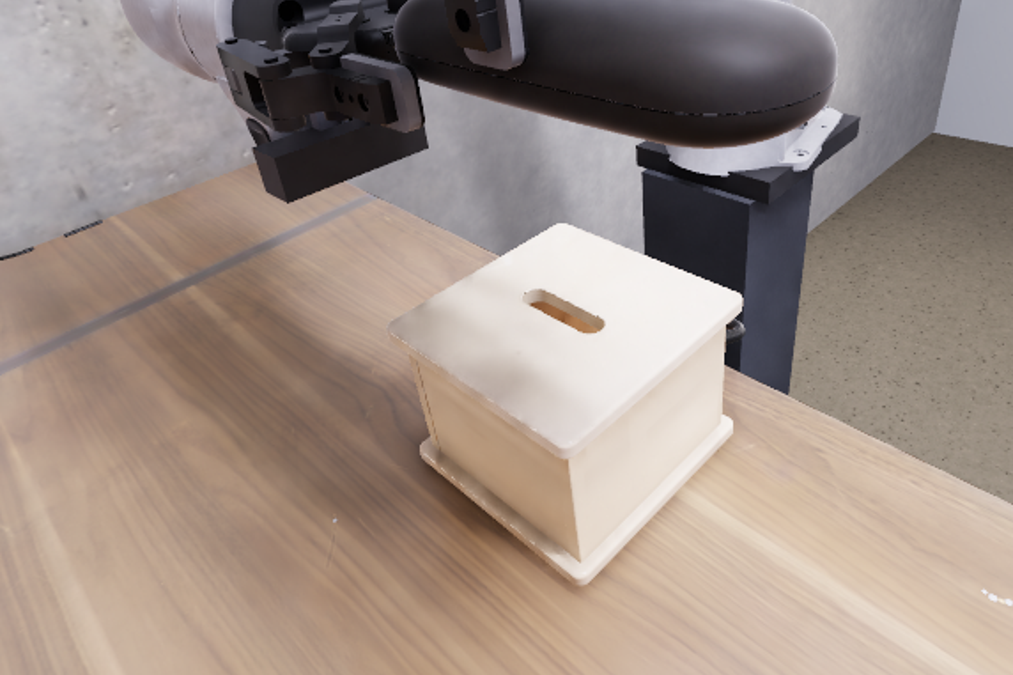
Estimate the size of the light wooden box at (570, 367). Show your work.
True span ~ 19.0 cm
Edge pixels: (456, 486), (669, 265)
Apparent span = sqrt((669 - 456)**2 + (486 - 265)**2) = 307 px
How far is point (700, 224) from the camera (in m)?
0.781
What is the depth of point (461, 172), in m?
1.177
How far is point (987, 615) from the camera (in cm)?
35.1
